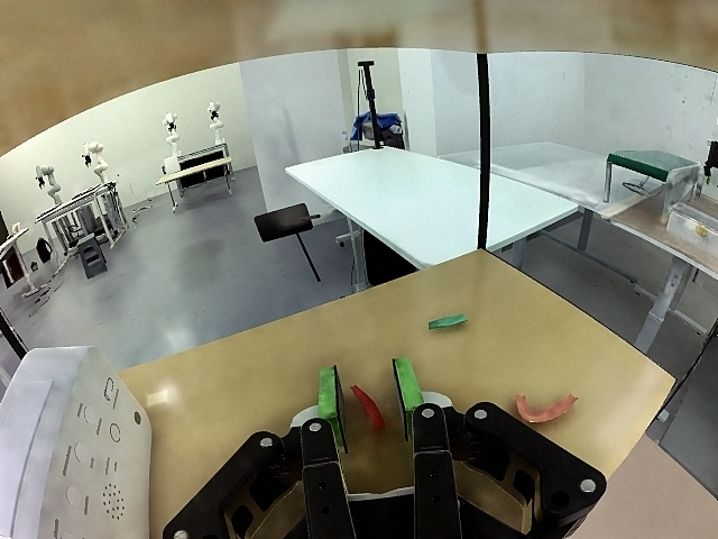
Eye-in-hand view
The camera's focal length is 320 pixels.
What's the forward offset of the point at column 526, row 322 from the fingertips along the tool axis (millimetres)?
32 millimeters
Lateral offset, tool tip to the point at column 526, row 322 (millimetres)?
right 106 millimeters
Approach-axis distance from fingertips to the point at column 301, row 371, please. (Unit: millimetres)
21 millimeters
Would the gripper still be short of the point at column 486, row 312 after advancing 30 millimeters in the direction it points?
yes
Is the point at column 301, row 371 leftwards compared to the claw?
yes
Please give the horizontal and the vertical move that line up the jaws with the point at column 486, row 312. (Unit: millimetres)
right 83 millimeters, up 10 millimeters
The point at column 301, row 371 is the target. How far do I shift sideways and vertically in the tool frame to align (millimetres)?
left 36 millimeters, down 10 millimeters
